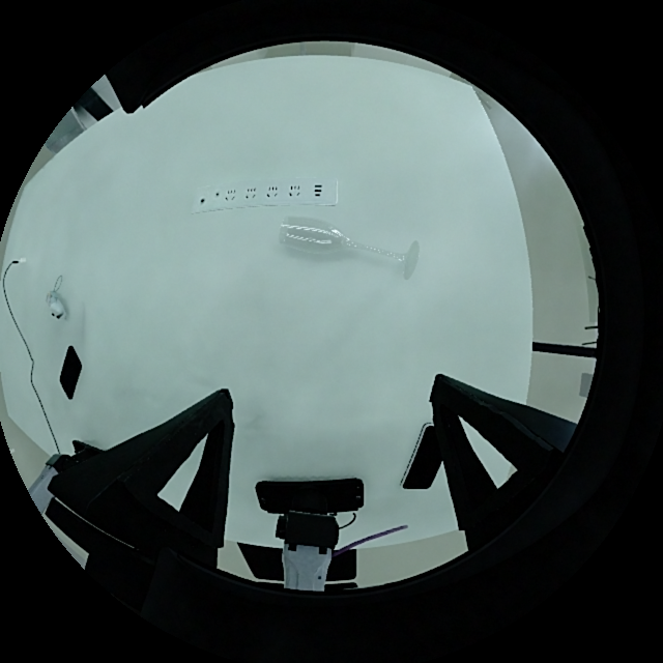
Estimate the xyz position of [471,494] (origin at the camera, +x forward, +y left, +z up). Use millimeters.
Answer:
(63, -53, -62)

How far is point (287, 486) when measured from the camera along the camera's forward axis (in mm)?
357

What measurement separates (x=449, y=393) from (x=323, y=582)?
291 millimetres

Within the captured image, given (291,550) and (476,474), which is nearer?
(476,474)

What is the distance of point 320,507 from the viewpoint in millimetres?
312

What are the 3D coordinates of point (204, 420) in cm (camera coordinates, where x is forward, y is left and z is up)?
(7.1, 4.4, -3.1)

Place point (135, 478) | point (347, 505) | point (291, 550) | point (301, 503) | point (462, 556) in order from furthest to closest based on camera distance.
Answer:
point (347, 505), point (301, 503), point (291, 550), point (135, 478), point (462, 556)

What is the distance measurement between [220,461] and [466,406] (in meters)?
0.09

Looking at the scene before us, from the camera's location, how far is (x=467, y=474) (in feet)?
0.23

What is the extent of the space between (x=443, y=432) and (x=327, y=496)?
0.38 meters

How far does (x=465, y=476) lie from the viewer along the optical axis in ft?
0.23

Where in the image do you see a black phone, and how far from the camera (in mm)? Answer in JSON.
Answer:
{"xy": [427, 447], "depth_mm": 391}

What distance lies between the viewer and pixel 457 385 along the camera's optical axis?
7.8 centimetres

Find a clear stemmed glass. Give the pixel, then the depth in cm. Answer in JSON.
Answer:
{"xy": [304, 229], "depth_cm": 32.8}

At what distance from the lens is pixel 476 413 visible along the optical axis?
0.205 feet

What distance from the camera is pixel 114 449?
0.04m

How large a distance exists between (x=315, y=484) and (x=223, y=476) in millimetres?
359

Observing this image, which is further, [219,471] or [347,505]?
[347,505]

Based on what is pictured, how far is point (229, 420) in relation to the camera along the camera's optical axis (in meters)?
0.09
